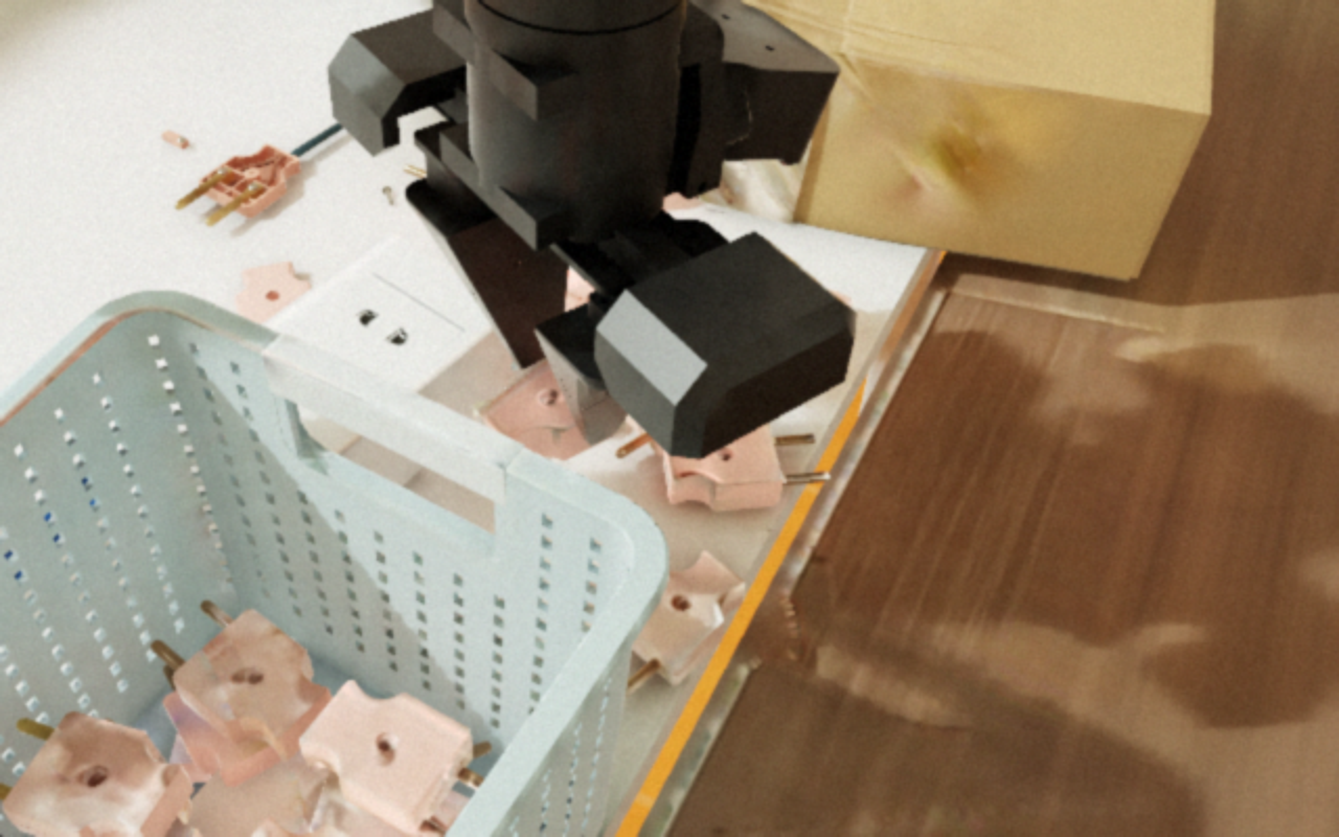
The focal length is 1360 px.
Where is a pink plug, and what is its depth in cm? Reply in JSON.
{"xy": [381, 771], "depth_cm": 38.3}
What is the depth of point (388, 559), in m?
0.41
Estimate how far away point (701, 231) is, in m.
0.39
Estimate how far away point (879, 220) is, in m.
0.61
